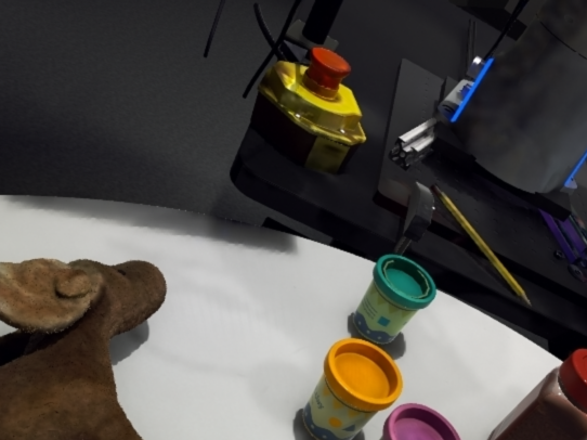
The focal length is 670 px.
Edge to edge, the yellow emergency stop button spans 11.9 cm.
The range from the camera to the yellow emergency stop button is 61.1 cm.
